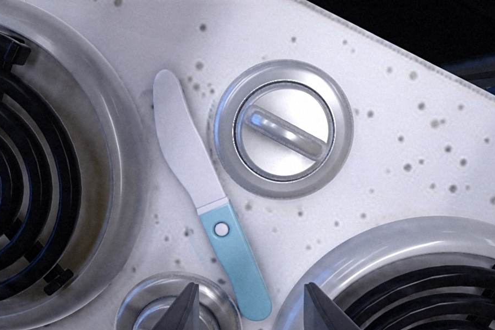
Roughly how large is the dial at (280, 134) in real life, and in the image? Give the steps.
Physical size ≈ 3.6 cm
Edge pixels: (249, 166), (319, 96)
Size in pixels = sqrt((319 - 249)^2 + (166 - 96)^2) = 99 px
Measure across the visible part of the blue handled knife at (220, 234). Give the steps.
Physical size ≈ 10.6 cm
Edge pixels: (154, 79), (258, 321)
Size in pixels = sqrt((258 - 154)^2 + (321 - 79)^2) = 263 px
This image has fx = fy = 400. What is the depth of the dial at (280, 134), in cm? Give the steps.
Depth = focal length * physical size / size in pixels = 400 * 3.6 / 99 = 14.5 cm
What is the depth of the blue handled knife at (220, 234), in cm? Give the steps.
Depth = focal length * physical size / size in pixels = 400 * 10.6 / 263 = 16.1 cm
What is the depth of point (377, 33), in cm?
45.8
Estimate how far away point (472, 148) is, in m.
0.159
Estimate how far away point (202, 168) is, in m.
0.159
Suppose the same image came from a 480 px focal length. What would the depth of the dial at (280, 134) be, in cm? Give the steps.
Depth = focal length * physical size / size in pixels = 480 * 3.6 / 99 = 17.5 cm
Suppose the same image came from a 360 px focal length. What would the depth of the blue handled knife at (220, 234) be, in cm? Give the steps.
Depth = focal length * physical size / size in pixels = 360 * 10.6 / 263 = 14.5 cm
